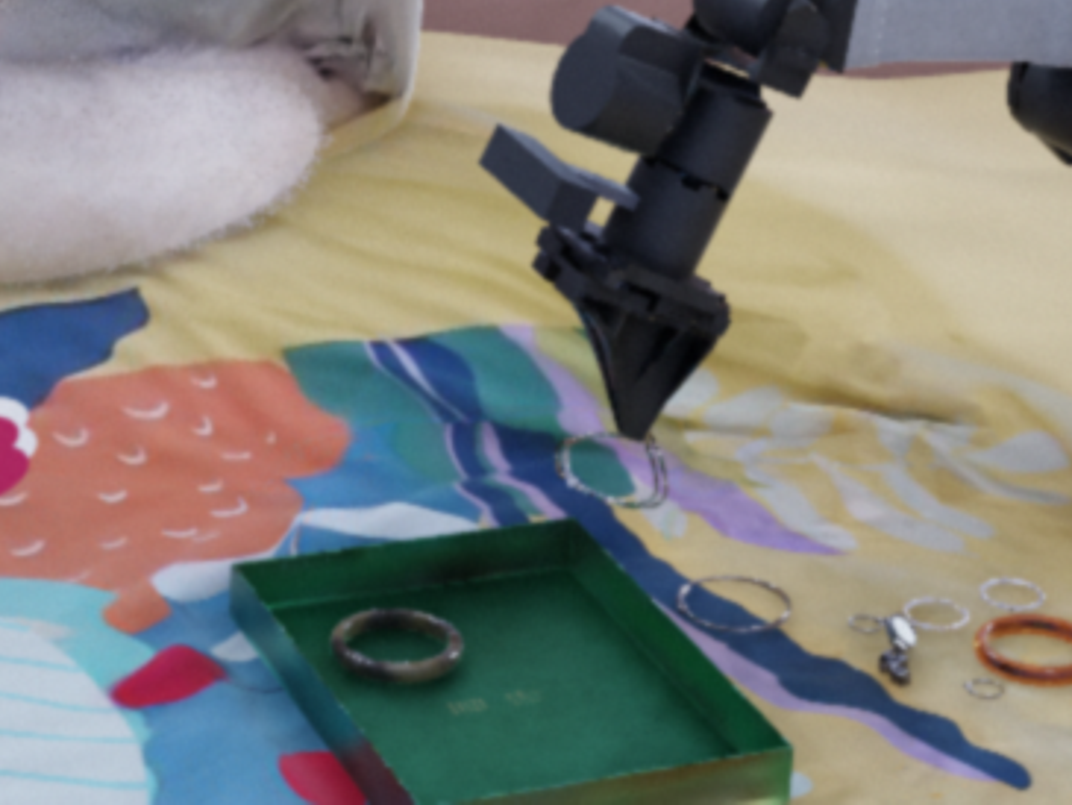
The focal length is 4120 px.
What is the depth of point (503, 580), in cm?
244.4
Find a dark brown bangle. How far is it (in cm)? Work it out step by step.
Location: (342, 659)
Edges: (328, 646), (461, 646)
Apparent size = 461 - 328 = 133 px
Actual size: about 7.5 cm
Distance = focal length * actual size / apparent size = 4120 * 7.5 / 133 = 232.3 cm
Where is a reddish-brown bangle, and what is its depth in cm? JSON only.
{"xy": [1035, 674], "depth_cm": 235.4}
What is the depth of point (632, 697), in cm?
231.7
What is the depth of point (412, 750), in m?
2.25
